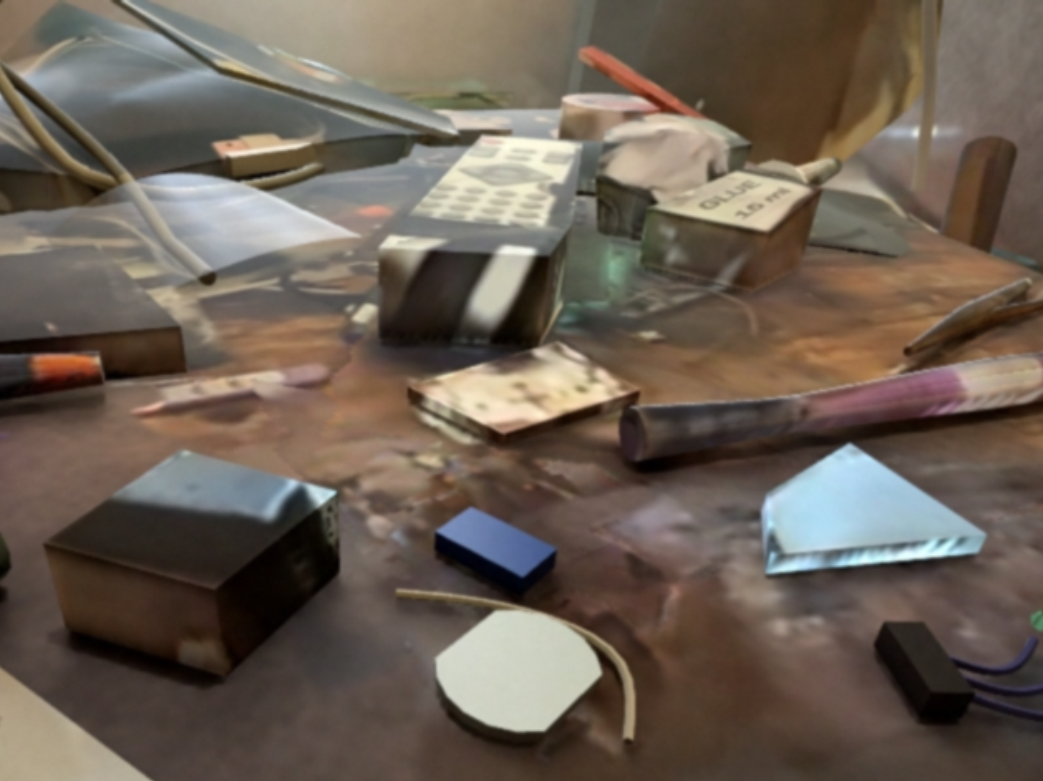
width (the glue container near [773, 209]) ... 4.8 centimeters
depth at the glue container near [773, 209] ... 25.9 centimeters
line length the translucent plastic sheet near [181, 219] to the remote control near [506, 239] ... 10.7 centimeters
distance camera to the flat four-sided scrap ... 15.0 centimeters
